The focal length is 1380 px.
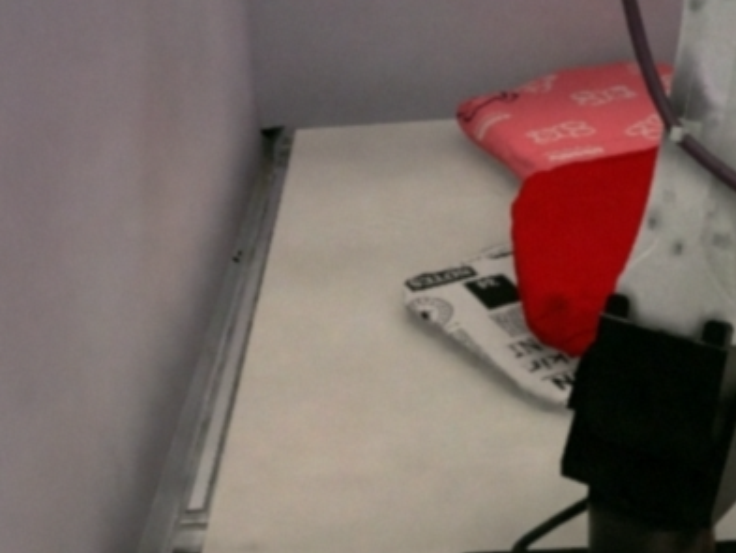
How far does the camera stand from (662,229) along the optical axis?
0.638 m

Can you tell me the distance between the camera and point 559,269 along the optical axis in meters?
0.951

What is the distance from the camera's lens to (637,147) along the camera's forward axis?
117.7cm

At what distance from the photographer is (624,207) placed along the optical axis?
1.040 meters

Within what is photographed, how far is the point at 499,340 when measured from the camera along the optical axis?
94.9 cm

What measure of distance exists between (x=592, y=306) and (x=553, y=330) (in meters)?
0.036

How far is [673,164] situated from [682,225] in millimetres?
29

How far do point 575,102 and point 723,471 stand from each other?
27.52 inches

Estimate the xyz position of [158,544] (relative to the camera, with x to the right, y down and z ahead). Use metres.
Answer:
(-0.132, 0.169, 0.873)

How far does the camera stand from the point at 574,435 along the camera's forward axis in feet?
2.217

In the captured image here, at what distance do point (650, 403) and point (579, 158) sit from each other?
0.547 metres

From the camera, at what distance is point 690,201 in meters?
0.627

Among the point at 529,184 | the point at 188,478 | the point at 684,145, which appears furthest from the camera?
the point at 529,184

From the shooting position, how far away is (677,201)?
2.071 ft

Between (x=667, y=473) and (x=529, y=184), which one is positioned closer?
(x=667, y=473)

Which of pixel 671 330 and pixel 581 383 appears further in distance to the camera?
pixel 581 383

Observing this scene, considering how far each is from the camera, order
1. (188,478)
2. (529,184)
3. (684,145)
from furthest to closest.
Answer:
1. (529,184)
2. (188,478)
3. (684,145)

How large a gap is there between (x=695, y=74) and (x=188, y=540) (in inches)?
16.30

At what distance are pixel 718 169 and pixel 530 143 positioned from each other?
1.955 ft

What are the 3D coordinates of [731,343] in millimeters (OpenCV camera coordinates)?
(164, 30, 622)

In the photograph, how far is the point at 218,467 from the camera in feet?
3.002

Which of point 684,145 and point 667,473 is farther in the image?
point 667,473

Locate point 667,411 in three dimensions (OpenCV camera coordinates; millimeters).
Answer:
(138, 62, 634)
